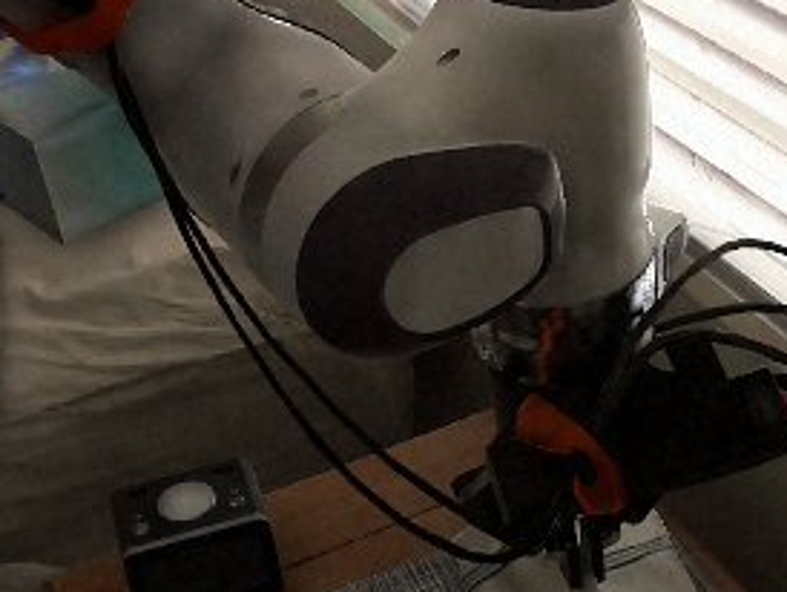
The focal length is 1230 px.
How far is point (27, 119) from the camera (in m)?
1.111
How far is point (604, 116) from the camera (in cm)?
47.4
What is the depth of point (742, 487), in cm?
99.2
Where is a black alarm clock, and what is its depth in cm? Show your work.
Position in the image: (228, 564)
Edge pixels: (120, 565), (269, 520)
Apparent span = sqrt((269 - 120)**2 + (565 - 520)**2) = 156 px
Physical span ~ 9.9 cm
Distance from the camera = focal length * physical span / apparent span = 1230 * 9.9 / 156 = 78.1 cm
